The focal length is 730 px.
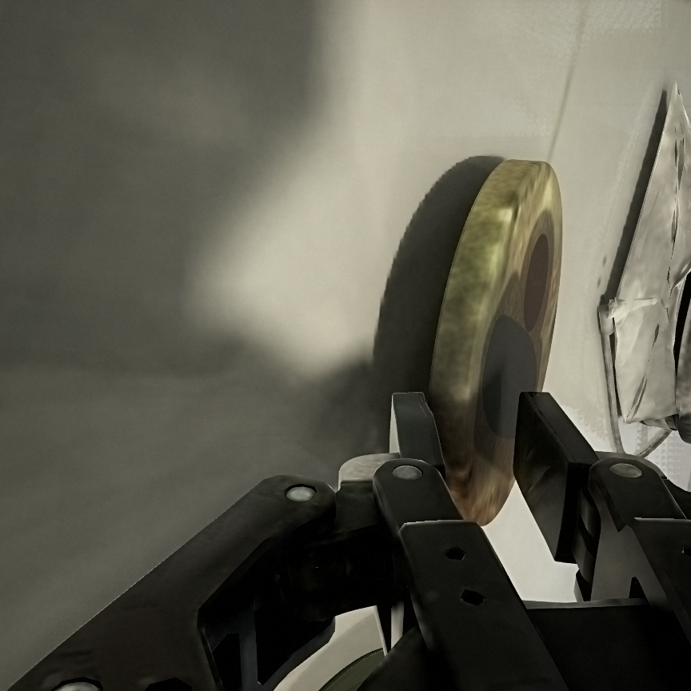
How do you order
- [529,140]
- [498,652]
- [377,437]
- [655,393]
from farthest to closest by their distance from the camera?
[655,393] > [529,140] > [377,437] > [498,652]

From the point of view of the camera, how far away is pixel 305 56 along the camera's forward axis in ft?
0.469

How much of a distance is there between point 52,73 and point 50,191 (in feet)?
0.054

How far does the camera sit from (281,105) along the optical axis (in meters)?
0.141

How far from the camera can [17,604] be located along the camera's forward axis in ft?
0.394

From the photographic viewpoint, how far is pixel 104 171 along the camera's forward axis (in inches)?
4.55

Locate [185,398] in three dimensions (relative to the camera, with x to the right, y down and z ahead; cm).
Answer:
(-3.0, 1.0, 13.8)

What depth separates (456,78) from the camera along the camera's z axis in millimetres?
184

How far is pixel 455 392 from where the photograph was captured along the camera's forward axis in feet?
0.519

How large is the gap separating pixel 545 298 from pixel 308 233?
0.313 feet

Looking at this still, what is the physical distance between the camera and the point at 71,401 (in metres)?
0.120

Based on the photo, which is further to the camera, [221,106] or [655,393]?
[655,393]

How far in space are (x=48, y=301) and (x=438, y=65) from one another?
0.111 meters

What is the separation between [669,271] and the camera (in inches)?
12.40

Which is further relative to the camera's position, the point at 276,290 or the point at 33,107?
the point at 276,290

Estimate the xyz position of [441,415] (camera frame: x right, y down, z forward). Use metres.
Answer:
(0.021, 0.016, 0.161)

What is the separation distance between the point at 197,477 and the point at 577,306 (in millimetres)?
185
